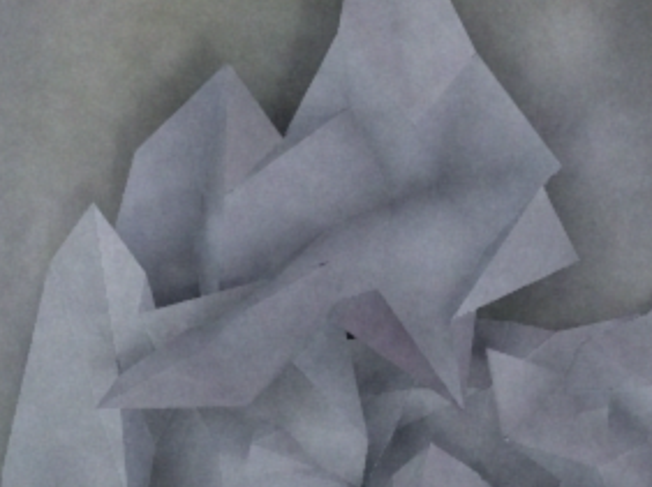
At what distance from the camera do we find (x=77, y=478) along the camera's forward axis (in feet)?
1.738

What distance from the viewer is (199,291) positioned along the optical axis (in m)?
0.536

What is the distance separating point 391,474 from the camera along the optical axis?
51.6 centimetres

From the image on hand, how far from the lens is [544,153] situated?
0.514 metres

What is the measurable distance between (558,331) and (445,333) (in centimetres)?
1.4

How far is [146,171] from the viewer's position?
1.725 feet

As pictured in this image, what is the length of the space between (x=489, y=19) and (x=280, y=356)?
0.055 meters

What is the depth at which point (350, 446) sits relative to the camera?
0.516 metres

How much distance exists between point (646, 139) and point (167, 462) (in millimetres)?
72

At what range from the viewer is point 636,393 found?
1.633ft

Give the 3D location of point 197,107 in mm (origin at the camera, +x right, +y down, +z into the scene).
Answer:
(-16, -17, 525)

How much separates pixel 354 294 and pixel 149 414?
33 millimetres

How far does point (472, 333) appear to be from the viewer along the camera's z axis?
1.668ft

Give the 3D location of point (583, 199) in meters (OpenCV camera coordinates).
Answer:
(0.031, -0.005, 0.519)

